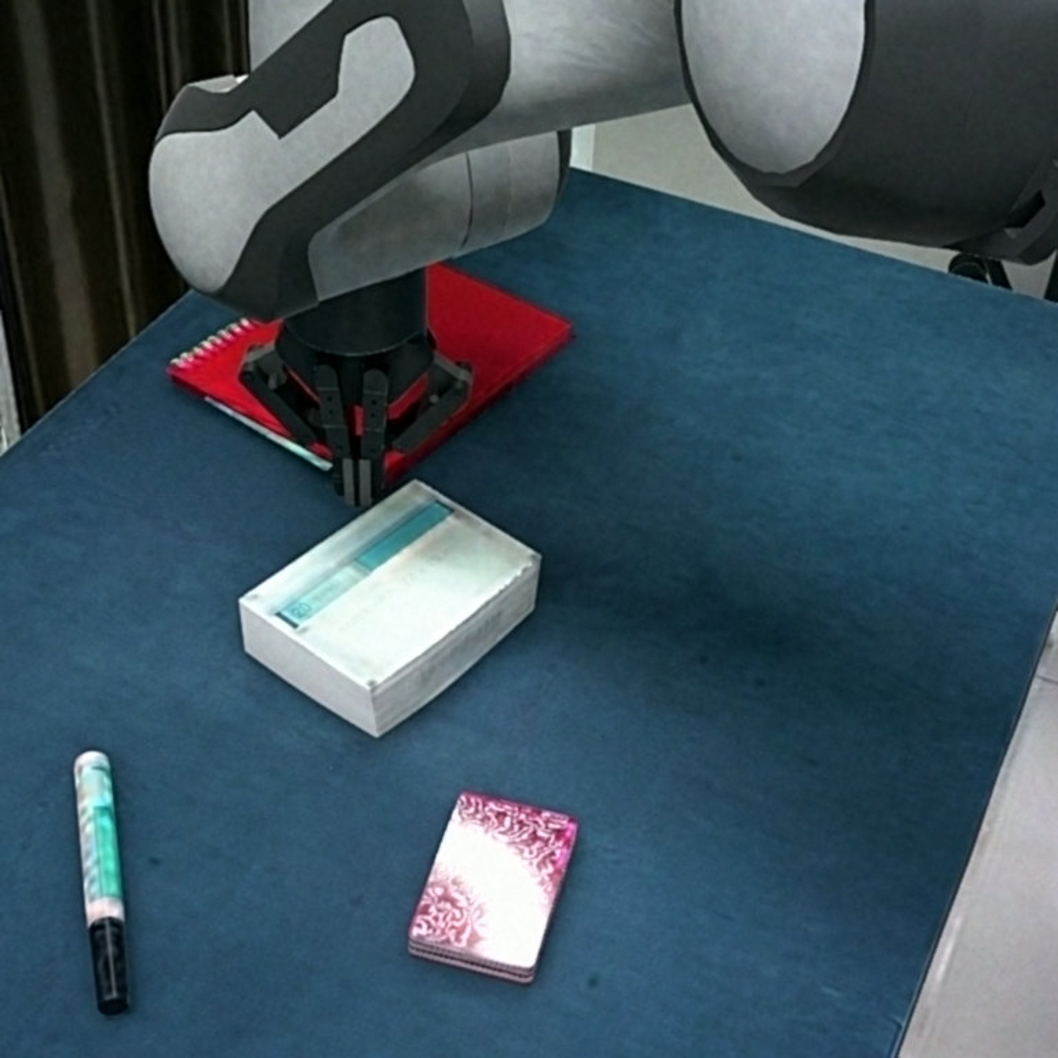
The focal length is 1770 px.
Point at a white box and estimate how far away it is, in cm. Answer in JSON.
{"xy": [405, 623], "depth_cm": 92.3}
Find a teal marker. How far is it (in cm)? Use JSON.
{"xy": [102, 821], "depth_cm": 84.5}
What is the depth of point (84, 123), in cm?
164.0
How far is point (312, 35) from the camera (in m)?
0.611
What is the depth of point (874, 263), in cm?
127.6
